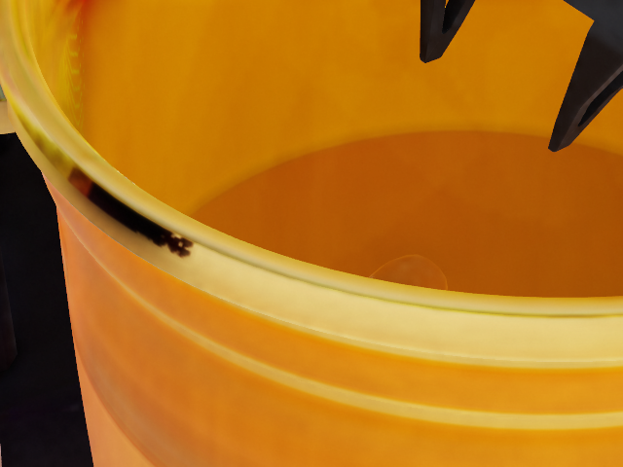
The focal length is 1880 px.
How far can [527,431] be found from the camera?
677mm

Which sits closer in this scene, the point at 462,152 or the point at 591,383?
the point at 591,383

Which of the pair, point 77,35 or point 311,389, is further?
point 77,35

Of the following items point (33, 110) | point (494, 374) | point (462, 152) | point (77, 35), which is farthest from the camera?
point (462, 152)

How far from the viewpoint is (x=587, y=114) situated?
812 mm

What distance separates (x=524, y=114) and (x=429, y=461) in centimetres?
42.1

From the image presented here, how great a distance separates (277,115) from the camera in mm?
1045

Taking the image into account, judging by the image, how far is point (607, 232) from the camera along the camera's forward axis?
3.651ft

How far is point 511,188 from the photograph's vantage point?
1.12 metres

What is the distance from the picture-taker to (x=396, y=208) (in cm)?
112.5

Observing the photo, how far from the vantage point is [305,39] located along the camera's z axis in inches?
40.26

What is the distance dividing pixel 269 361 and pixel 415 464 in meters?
0.07

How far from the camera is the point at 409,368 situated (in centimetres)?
65.2

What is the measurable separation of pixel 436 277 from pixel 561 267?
0.09 m

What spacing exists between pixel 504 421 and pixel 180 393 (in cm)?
13.7

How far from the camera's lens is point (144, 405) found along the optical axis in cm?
77.0

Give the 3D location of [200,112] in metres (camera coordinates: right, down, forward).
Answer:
(-0.059, -0.064, 1.000)

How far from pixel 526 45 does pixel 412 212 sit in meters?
0.14

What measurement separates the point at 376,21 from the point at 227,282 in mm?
422

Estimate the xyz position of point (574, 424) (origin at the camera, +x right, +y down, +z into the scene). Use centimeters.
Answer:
(9.4, 6.9, 67.4)

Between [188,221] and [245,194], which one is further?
[245,194]

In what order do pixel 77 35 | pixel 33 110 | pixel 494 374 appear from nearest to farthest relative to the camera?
pixel 494 374
pixel 33 110
pixel 77 35

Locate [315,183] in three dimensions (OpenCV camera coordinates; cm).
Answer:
(0.3, -2.9, 109.2)
